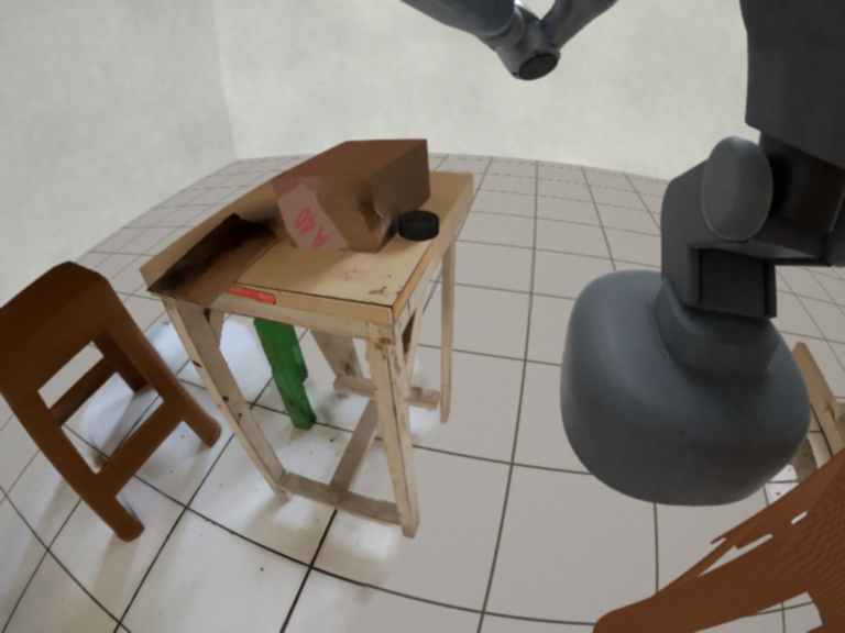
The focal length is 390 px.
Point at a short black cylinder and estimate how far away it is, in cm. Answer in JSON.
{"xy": [425, 229], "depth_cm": 36.4}
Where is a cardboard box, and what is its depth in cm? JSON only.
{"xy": [353, 202], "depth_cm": 34.1}
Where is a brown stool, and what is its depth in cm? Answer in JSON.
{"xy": [55, 310], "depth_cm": 44.7}
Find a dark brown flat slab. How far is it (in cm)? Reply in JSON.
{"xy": [239, 248], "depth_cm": 35.4}
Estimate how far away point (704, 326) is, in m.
0.539
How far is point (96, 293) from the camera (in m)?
0.510
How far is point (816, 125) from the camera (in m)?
0.235
